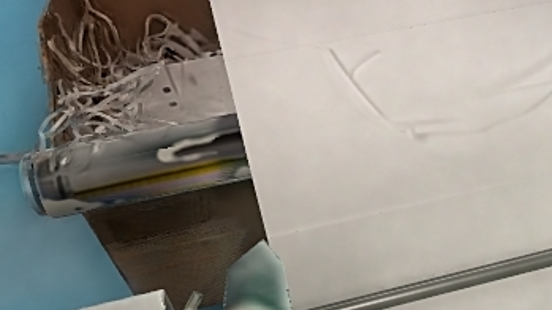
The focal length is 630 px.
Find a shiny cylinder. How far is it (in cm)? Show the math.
Position in the image: (97, 165)
Opposite edges: (126, 133), (140, 200)
Span in the image = √((140 − 126)² + (200 − 133)²) = 68 px
True span ≈ 7.6 cm
Distance from the camera = focal length × true span ÷ span in the image = 630 × 7.6 ÷ 68 = 70.4 cm
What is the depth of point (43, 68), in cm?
86.3
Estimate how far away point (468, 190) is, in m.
0.404
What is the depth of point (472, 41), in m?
0.485
